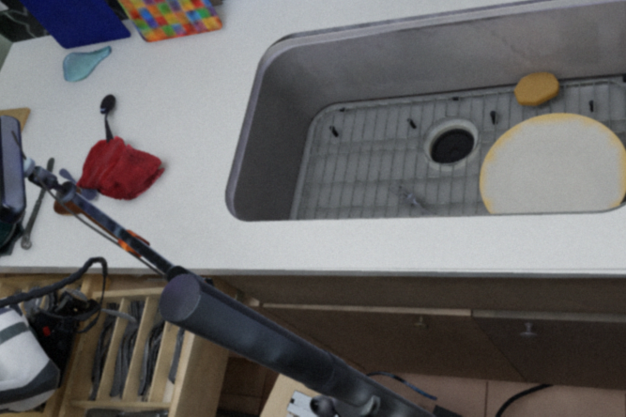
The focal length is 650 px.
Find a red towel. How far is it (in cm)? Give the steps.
Pixel: (128, 177)
Edges: (108, 197), (133, 148)
Apparent size = sqrt((133 - 108)^2 + (197 - 148)^2) = 55 px
Physical size ≈ 11.0 cm
Distance = focal length * physical size / apparent size = 650 * 11.0 / 55 = 130.0 cm
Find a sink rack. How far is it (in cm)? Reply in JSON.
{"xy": [494, 119], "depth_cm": 133.1}
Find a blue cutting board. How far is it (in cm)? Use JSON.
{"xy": [68, 12], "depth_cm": 156.1}
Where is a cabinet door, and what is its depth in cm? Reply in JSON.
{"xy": [431, 342], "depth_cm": 144.0}
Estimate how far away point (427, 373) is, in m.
1.785
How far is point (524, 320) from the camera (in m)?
1.165
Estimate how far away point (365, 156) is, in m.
1.442
